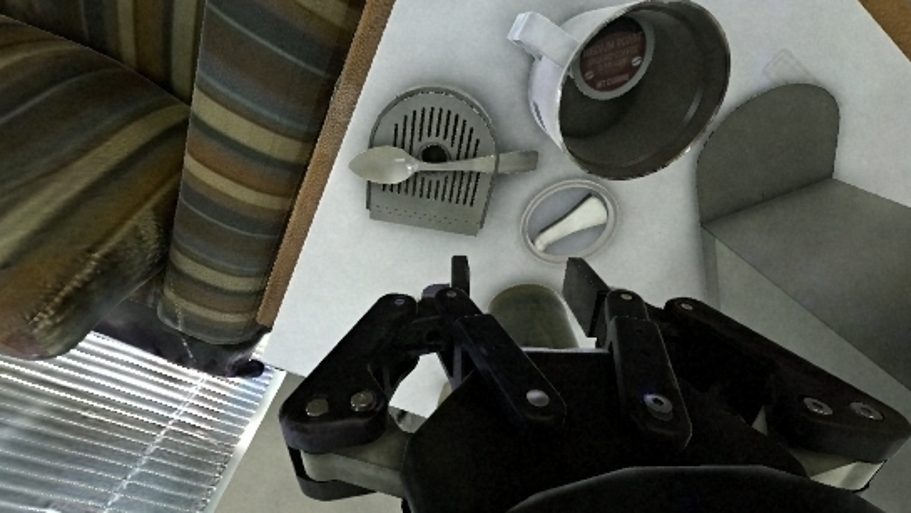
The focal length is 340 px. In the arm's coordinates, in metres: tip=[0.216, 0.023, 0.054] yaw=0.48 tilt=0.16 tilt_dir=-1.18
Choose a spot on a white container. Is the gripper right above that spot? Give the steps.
White container: pixel (681, 96)
Spot straight below the gripper: (492, 179)
Error right in the picture ≈ 0.108 m
Error up in the picture ≈ 0.070 m
Picture right, in the arm's axes = (cos(yaw), sin(yaw)) = (cos(0.48), sin(0.48)) = (0.887, 0.462)
Picture up, in the arm's axes = (-sin(yaw), cos(yaw)) = (-0.462, 0.887)
Move = error right × picture right + error up × picture up = 0.108 × (0.887, 0.462) + 0.070 × (-0.462, 0.887) = (0.063, 0.112) m
Target = tip + move = (0.216, 0.023) + (0.063, 0.112) = (0.279, 0.135) m
Length of the move = √(0.063² + 0.112²) = 0.129 m
Lined up (within 0.02 m)? 0.129 ≥ 0.02, so no
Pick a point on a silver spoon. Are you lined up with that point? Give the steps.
Silver spoon: pixel (383, 167)
Spot straight below the gripper: (492, 179)
Error right in the picture ≈ -0.090 m
Error up in the picture ≈ 0.009 m
Picture right, in the arm's axes = (cos(yaw), sin(yaw)) = (cos(0.48), sin(0.48)) = (0.887, 0.462)
Picture up, in the arm's axes = (-sin(yaw), cos(yaw)) = (-0.462, 0.887)
Move = error right × picture right + error up × picture up = -0.090 × (0.887, 0.462) + 0.009 × (-0.462, 0.887) = (-0.084, -0.034) m
Target = tip + move = (0.216, 0.023) + (-0.084, -0.034) = (0.132, -0.011) m
Length of the move = √((-0.084)² + (-0.034)²) = 0.091 m
Lined up (within 0.02 m)? 0.091 ≥ 0.02, so no
